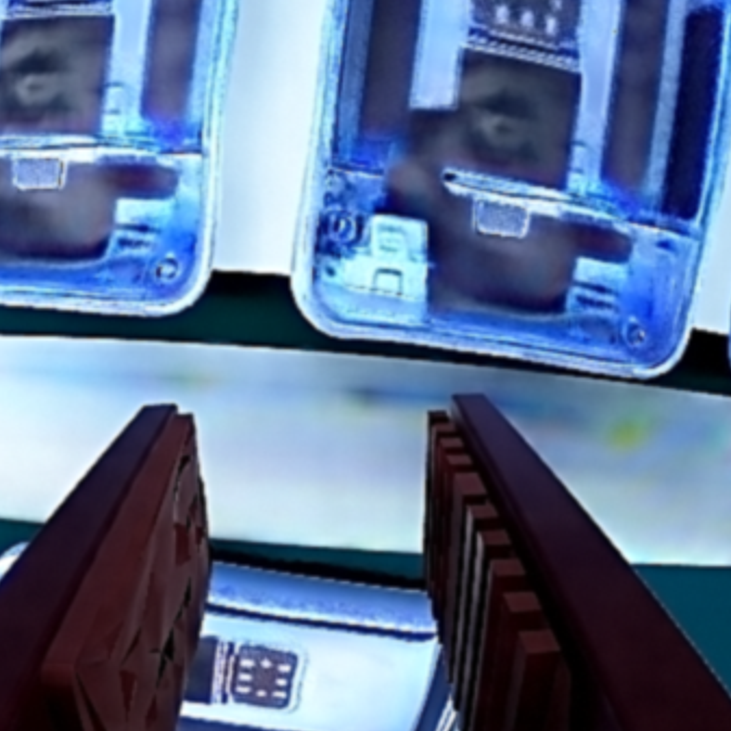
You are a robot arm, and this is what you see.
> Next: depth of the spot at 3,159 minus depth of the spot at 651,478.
-0.030 m
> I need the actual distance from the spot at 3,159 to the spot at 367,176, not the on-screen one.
0.061 m
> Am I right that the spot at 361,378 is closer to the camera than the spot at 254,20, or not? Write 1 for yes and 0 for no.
0
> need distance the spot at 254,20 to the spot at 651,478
0.113 m
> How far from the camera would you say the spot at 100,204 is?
0.106 m
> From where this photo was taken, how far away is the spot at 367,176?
0.108 m
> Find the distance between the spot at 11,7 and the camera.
0.097 m
